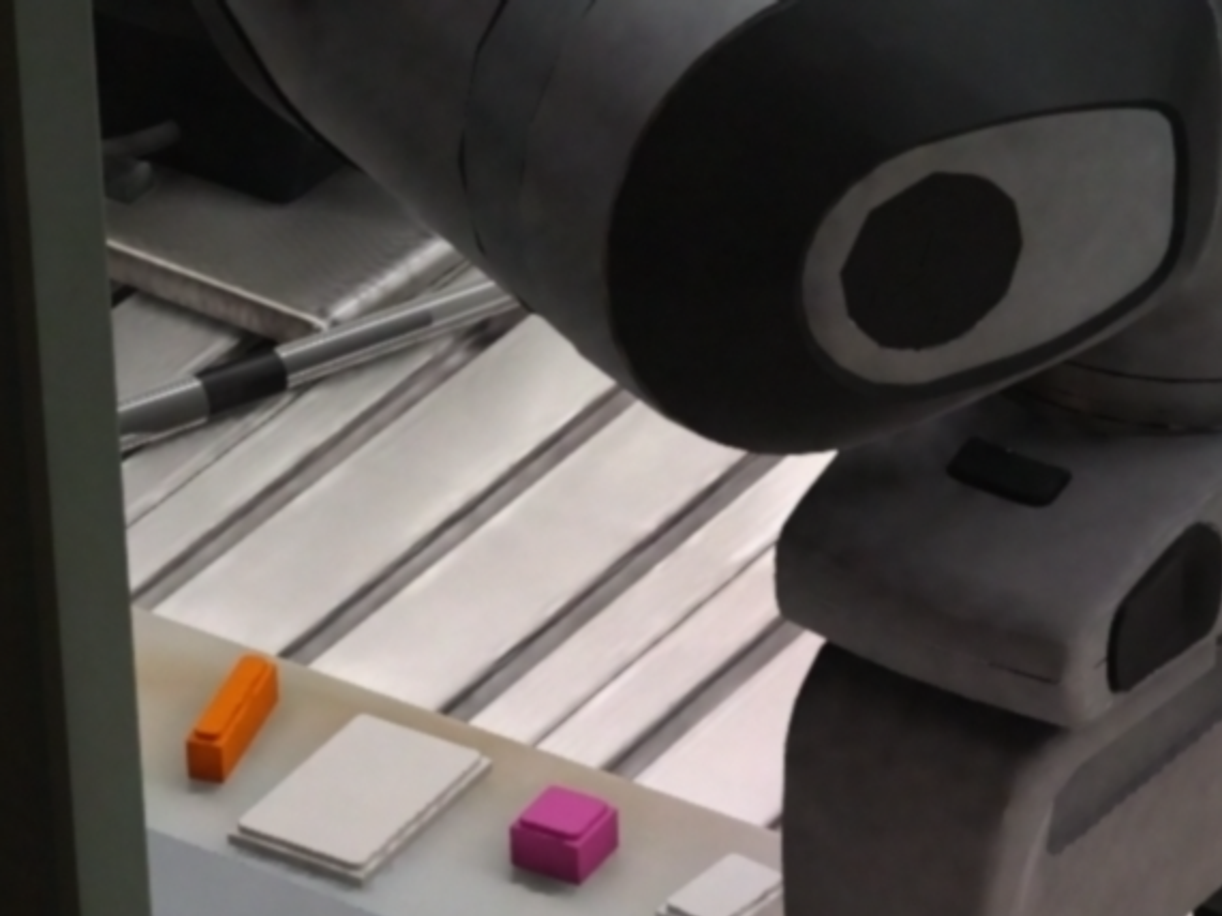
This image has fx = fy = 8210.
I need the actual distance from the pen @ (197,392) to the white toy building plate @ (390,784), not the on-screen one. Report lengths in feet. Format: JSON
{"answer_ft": 0.5}

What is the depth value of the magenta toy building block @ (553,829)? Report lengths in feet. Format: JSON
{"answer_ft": 5.3}

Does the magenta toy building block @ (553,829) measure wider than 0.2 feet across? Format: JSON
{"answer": false}

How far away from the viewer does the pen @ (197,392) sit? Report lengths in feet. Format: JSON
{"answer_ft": 5.8}

